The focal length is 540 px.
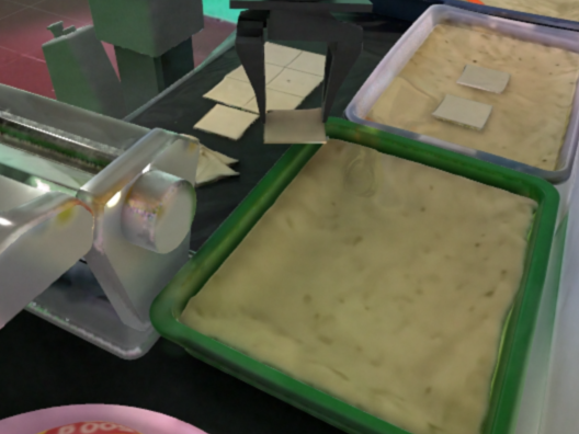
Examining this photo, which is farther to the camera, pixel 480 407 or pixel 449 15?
pixel 449 15

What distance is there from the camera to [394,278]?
396mm

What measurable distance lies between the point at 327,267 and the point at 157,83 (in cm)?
82.1

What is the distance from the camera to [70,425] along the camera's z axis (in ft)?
0.886

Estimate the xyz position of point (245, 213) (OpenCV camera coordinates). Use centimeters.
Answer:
(-3.3, -0.3, 40.6)

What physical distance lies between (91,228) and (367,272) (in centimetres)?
20.3

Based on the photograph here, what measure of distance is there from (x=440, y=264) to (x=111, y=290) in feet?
0.771

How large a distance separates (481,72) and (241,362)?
1.569 ft

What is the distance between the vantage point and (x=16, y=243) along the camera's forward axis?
234 millimetres

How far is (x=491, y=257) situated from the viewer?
1.329 feet

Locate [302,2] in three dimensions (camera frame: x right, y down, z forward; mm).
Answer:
(9, -152, 382)

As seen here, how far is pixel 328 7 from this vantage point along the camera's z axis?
0.384 meters

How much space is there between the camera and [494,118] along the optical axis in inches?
22.29

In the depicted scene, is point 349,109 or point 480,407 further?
point 349,109

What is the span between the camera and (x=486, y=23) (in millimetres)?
693

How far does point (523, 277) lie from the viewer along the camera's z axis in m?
0.375

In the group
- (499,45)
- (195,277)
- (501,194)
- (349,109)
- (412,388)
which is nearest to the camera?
(412,388)
